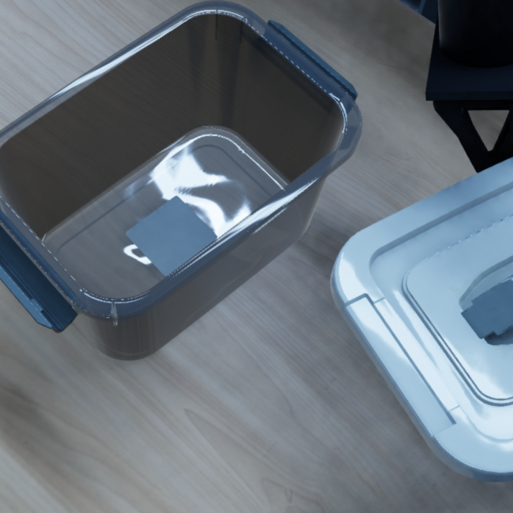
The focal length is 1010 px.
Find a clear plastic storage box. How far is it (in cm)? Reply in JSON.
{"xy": [147, 156], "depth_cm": 80.1}
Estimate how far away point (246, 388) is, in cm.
71.8
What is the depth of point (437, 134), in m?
0.821
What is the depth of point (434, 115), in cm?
83.0
